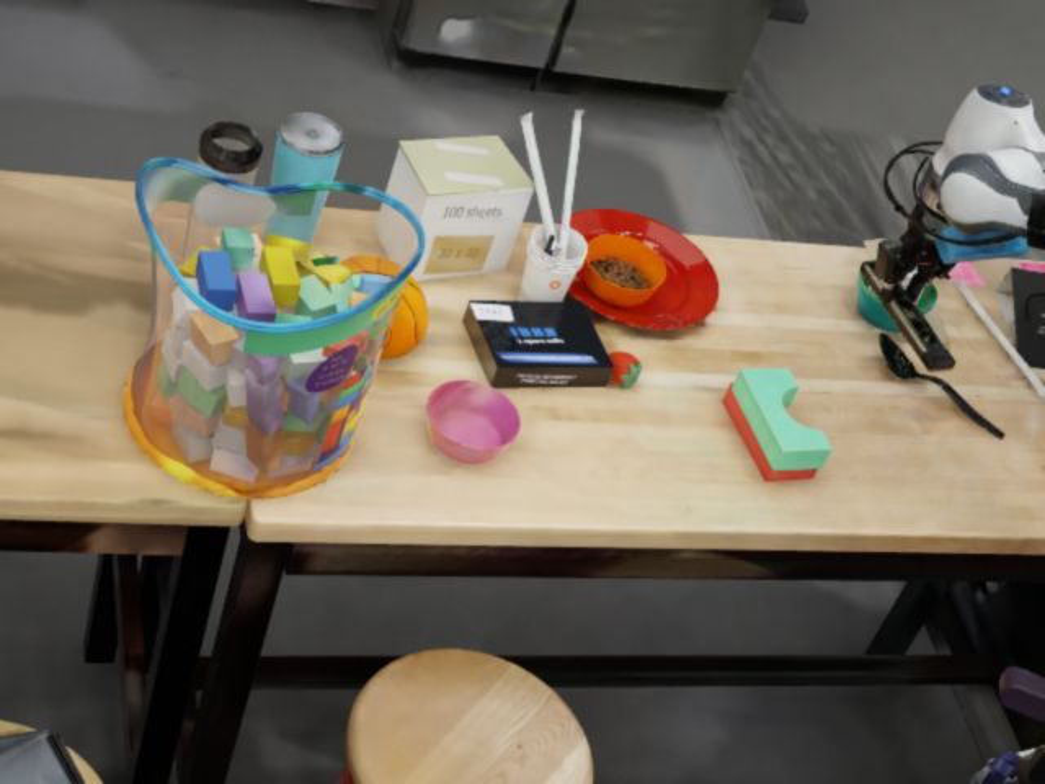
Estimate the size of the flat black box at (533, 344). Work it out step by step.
Real size ~ 17.7 cm
Edge pixels: (472, 344), (602, 344)
Size in the image = 602 - 472 = 130 px
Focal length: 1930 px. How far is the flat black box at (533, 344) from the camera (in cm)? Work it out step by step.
Depth = focal length * real size / size in the image = 1930 * 17.7 / 130 = 262.8 cm
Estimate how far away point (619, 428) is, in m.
2.544
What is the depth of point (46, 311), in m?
2.419
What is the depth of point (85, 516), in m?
2.231
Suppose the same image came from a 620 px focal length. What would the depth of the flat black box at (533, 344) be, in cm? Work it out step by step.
Depth = focal length * real size / size in the image = 620 * 17.7 / 130 = 84.4 cm
